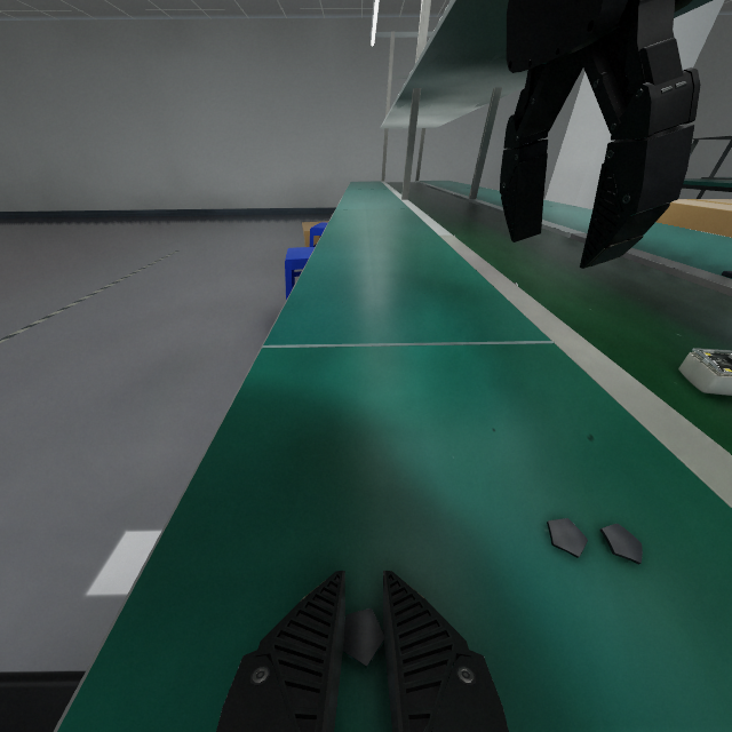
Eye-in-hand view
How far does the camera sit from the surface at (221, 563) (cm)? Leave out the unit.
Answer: 15.3
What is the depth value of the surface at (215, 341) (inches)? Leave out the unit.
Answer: 69.1
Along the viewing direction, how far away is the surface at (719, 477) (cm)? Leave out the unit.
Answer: 19.1
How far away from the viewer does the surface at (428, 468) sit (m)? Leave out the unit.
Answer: 0.199
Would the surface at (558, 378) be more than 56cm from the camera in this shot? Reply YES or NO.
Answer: NO
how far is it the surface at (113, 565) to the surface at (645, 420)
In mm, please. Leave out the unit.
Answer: 1189
